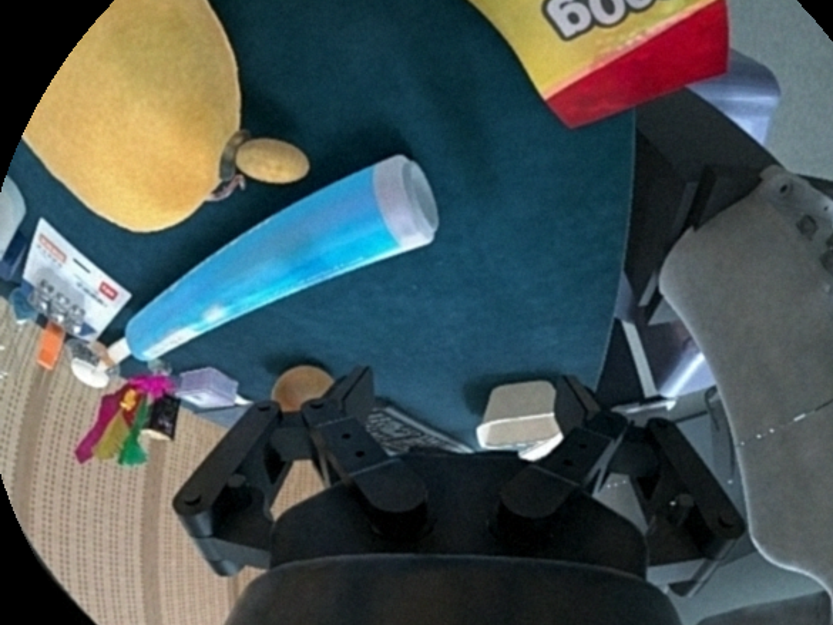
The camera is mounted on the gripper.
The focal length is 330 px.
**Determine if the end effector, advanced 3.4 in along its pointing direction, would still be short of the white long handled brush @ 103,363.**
No

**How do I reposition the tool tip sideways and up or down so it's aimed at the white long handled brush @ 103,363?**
Adjust 17.4 in to the left and 1.4 in down.

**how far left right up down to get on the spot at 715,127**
Roughly 8.8 in to the right and 7.5 in up.

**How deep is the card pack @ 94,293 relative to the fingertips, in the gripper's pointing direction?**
Approximately 0.8 in.

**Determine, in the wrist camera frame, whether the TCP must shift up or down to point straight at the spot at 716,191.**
Go up to aim at the spot at 716,191.

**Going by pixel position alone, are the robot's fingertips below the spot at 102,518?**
No.

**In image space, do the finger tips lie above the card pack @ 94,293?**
No.

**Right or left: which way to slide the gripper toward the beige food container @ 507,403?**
From what I can see, right.

